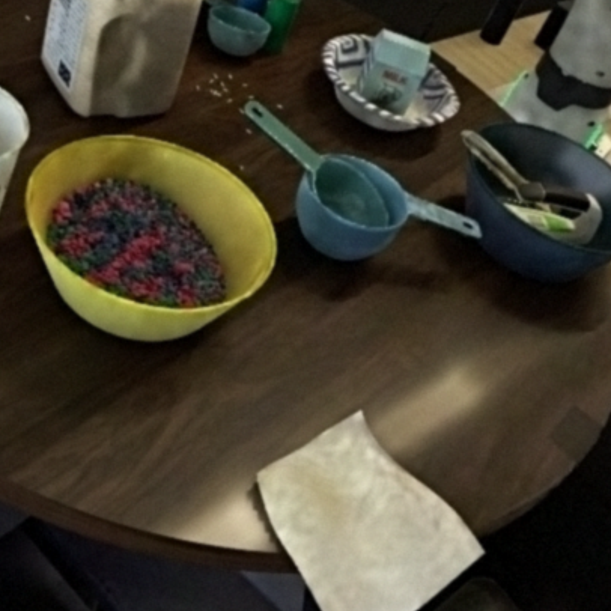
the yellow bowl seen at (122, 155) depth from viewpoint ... 0.685 m
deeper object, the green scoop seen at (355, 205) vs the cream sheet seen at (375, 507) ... the green scoop
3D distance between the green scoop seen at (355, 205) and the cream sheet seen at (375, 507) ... 0.287 m
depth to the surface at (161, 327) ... 0.603 m
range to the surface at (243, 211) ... 0.687 m
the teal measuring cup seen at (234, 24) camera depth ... 0.955 m
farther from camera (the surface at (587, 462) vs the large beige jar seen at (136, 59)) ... the surface at (587, 462)
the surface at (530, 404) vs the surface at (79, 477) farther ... the surface at (530, 404)
